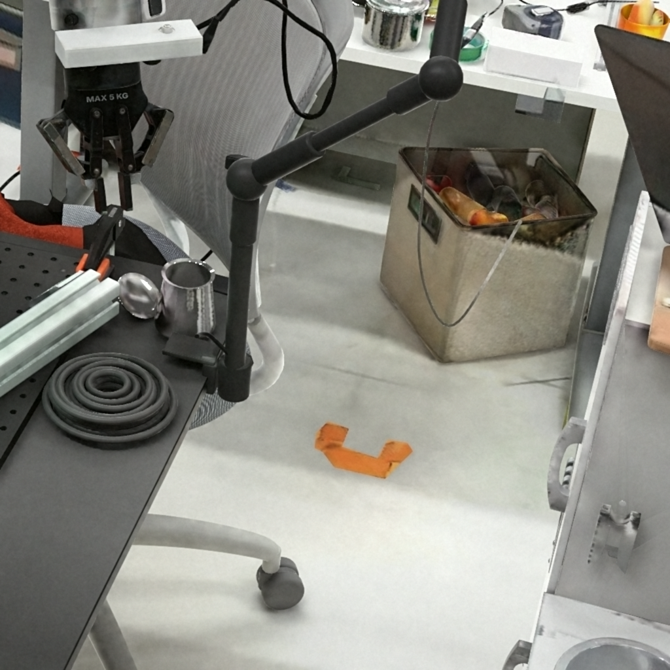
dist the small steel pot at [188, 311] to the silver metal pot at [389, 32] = 1.04 m
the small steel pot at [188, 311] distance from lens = 1.71 m
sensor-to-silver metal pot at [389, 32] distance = 2.62 m
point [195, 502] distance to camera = 2.71 m
